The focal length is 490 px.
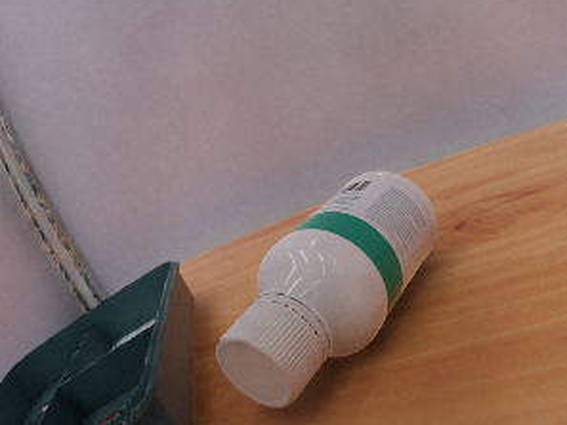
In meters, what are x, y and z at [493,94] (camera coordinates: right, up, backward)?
(0.162, 0.101, -0.361)

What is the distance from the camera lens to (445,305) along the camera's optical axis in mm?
158

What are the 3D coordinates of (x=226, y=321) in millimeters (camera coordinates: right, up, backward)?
(-32, -57, -257)

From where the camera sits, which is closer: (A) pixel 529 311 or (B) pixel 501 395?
(B) pixel 501 395

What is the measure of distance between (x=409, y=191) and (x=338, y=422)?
92 mm

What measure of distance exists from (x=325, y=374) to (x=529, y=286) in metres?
0.074

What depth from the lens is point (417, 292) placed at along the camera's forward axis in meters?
0.178

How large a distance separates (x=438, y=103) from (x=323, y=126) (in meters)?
0.100

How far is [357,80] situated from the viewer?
39.8 centimetres

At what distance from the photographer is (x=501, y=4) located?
335 millimetres

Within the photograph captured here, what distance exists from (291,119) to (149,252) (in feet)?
0.749

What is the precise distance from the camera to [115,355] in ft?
0.754

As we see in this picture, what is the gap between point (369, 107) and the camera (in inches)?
15.84

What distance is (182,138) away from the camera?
476 mm

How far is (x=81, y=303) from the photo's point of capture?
0.579 meters

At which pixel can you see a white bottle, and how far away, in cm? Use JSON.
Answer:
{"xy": [348, 292], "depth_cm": 14.1}
